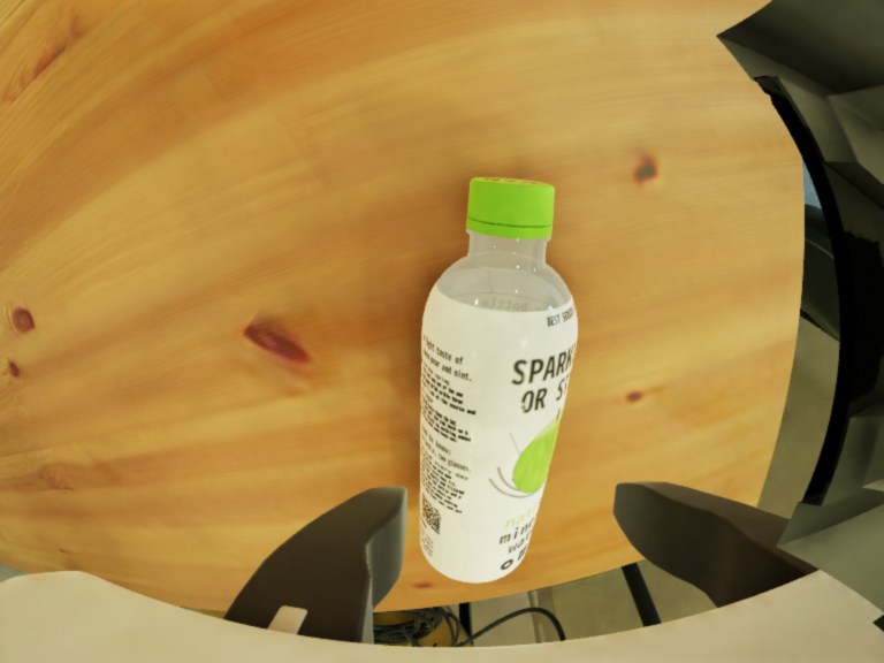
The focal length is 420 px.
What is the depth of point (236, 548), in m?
0.275
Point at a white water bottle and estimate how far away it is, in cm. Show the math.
Pixel: (473, 479)
Edge pixels: (421, 400), (561, 414)
Size in the image = sqrt((561 - 421)^2 + (414 - 400)^2) = 141 px
Actual size: about 5.5 cm
Distance = focal length * actual size / size in the image = 420 * 5.5 / 141 = 16.4 cm
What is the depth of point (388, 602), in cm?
30.3
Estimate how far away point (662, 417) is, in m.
0.223
